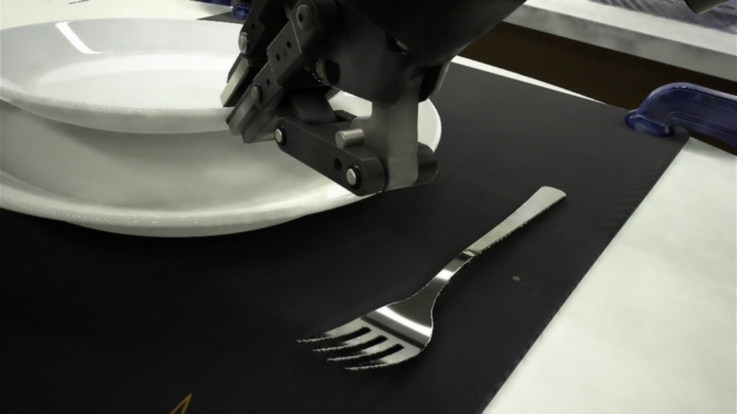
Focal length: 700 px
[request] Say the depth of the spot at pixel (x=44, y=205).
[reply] approximately 0.235m
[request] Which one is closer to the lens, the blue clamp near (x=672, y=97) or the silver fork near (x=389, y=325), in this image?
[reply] the silver fork
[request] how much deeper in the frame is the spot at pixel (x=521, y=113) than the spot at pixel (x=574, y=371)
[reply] approximately 0.201m
